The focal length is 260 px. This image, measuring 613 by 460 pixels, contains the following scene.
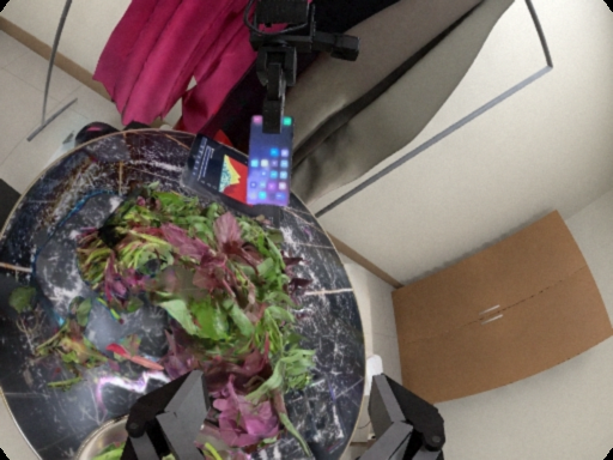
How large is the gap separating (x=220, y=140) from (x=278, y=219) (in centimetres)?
44.8

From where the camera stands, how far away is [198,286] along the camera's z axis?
13.12 inches

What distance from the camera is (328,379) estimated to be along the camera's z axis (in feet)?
1.576

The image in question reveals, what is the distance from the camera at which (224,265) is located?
363 millimetres

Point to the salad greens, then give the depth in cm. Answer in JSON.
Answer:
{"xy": [189, 218], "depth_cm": 36.3}

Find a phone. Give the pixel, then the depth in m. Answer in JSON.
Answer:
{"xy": [269, 151], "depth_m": 0.374}

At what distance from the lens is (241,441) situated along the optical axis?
0.242m

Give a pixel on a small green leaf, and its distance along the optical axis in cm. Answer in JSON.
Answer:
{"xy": [24, 295], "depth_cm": 16.8}

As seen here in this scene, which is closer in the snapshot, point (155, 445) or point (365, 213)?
point (155, 445)

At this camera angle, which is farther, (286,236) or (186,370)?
(286,236)

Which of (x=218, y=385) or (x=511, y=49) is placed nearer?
(x=218, y=385)

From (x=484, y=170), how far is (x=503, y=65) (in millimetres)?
774

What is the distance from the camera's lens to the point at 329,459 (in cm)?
36.8

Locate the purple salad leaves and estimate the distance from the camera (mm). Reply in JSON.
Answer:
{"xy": [195, 247], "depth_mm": 352}

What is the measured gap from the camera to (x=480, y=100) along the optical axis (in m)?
1.118

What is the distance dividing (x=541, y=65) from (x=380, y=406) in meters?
1.862

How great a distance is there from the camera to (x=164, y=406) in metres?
0.083

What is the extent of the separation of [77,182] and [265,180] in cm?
30.6

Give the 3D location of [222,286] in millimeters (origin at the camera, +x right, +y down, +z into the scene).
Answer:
(-118, 80, 343)

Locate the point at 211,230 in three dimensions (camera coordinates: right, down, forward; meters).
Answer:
(-0.151, 0.001, 0.393)

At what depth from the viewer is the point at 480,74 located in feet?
3.291
